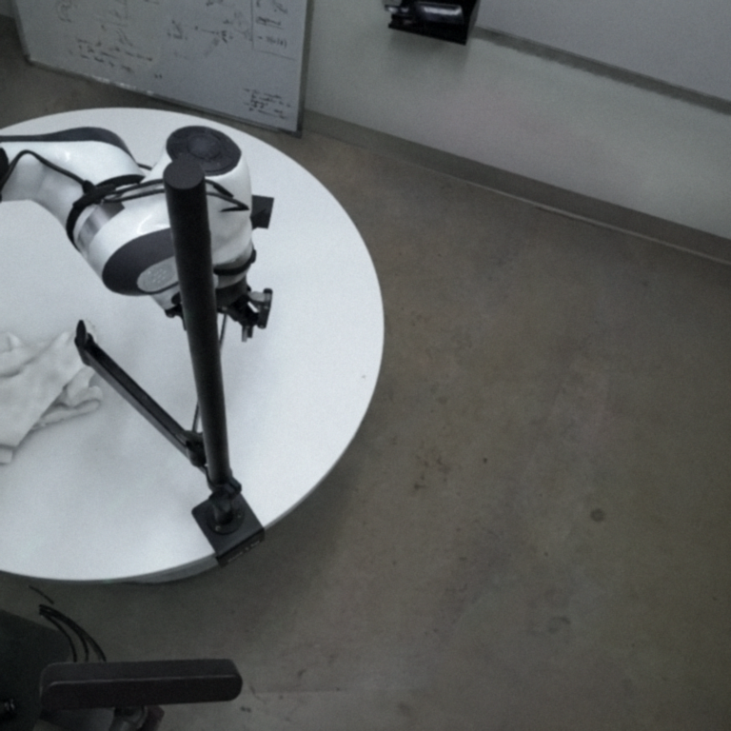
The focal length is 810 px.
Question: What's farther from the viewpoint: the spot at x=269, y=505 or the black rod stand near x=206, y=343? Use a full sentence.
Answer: Of the spot at x=269, y=505 and the black rod stand near x=206, y=343, the one farther from the camera is the spot at x=269, y=505.

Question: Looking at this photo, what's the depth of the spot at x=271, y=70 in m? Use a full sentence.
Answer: The depth of the spot at x=271, y=70 is 2.33 m.

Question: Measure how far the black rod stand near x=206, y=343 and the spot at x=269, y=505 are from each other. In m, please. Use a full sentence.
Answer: A string stretched from the black rod stand near x=206, y=343 to the spot at x=269, y=505 would measure 0.57 m.

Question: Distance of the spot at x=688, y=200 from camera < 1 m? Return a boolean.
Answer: False

